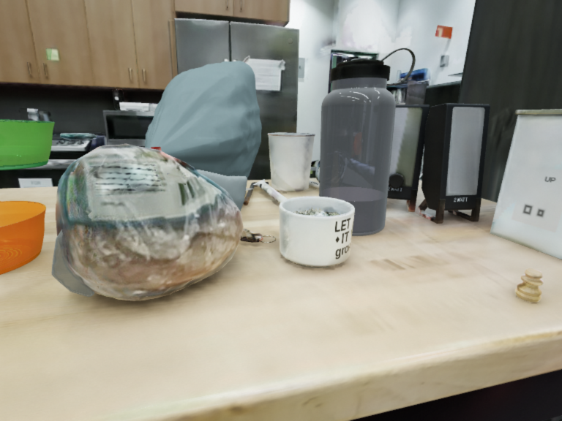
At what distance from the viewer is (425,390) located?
201 millimetres

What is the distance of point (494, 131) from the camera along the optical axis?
812 mm

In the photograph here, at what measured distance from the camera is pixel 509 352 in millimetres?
211

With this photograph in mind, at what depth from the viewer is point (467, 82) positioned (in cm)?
87.2

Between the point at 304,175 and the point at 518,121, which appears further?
the point at 304,175

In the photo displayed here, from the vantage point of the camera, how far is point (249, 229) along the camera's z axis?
0.414 m

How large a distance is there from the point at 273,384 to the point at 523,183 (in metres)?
0.376

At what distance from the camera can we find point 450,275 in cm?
29.8

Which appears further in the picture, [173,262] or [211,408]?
[173,262]

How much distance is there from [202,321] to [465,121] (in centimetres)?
42.5

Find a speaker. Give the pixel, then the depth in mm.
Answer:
(448, 145), 424 mm

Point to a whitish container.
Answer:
(285, 169)

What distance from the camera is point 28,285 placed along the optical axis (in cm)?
27.0

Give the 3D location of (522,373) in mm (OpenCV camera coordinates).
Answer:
(177, 120, 222)

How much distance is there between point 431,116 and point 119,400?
1.583ft

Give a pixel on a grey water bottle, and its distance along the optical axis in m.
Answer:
[362, 140], 0.355 m

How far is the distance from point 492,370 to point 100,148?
0.316 m

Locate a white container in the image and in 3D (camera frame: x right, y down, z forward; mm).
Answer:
(313, 219), at (31, 9, 287)

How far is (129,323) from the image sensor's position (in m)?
0.222

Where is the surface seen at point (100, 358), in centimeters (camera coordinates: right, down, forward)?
(-11.3, 9.3, 19.0)
